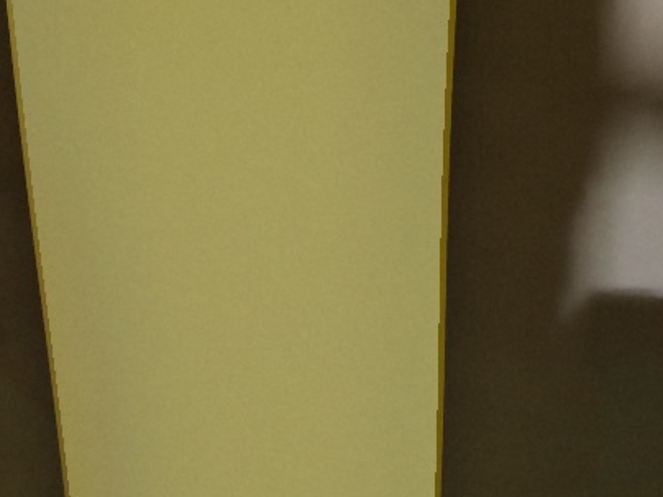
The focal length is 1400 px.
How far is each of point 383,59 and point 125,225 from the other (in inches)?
0.92

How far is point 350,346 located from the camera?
108 mm

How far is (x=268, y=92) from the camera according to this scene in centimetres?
9.9

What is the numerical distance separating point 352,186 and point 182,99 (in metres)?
0.014

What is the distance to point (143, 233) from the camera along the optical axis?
10.5cm

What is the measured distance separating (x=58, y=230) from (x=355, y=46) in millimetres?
27

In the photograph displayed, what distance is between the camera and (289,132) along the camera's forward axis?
100mm

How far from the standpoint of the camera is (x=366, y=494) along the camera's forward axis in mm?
115

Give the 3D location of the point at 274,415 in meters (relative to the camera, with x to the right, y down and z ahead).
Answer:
(-0.004, 0.013, 0.112)

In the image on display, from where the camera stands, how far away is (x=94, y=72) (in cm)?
9.9

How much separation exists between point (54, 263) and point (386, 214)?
0.084 ft

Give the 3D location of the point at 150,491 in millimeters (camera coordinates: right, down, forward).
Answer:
(-15, 20, 117)

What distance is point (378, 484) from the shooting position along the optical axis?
11.5 centimetres

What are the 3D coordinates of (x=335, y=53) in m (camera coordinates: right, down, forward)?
(0.000, -0.014, 0.097)

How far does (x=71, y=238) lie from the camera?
106 mm

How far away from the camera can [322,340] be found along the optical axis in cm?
10.8
